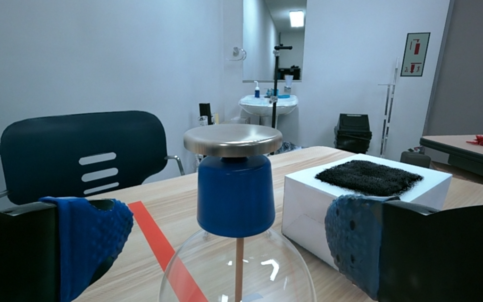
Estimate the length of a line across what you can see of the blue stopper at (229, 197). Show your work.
Real span ~ 5.6 cm
Endpoints: (228, 237), (233, 123)
Span in pixels = sqrt((233 - 228)**2 + (237 - 123)**2) = 114 px
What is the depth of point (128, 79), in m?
1.242
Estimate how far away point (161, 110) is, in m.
1.544
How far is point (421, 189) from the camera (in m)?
0.243
